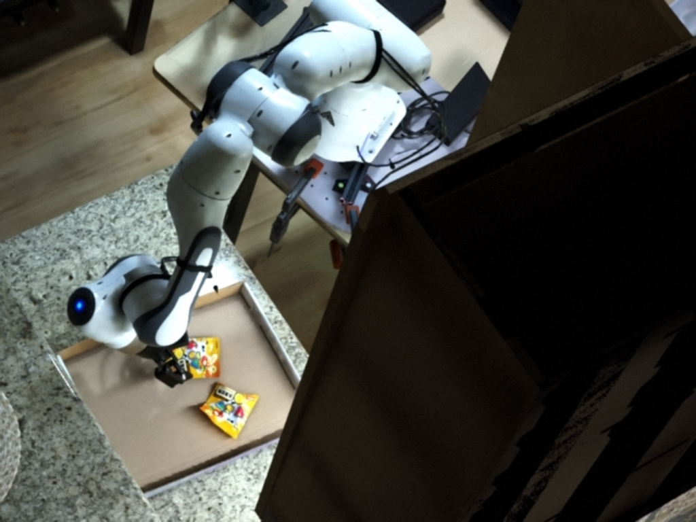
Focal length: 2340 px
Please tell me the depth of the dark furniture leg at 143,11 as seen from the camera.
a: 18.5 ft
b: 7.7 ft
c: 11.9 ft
a
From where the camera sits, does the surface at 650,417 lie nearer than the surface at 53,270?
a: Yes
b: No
a
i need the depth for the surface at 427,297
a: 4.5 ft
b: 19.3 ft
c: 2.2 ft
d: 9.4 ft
d
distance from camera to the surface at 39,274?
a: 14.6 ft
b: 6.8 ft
a
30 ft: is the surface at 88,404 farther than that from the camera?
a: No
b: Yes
a
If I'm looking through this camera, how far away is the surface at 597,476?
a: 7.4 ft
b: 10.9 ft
b
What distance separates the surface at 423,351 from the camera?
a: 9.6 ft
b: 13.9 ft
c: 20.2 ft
a
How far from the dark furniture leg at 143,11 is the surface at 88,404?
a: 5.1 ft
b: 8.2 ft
a
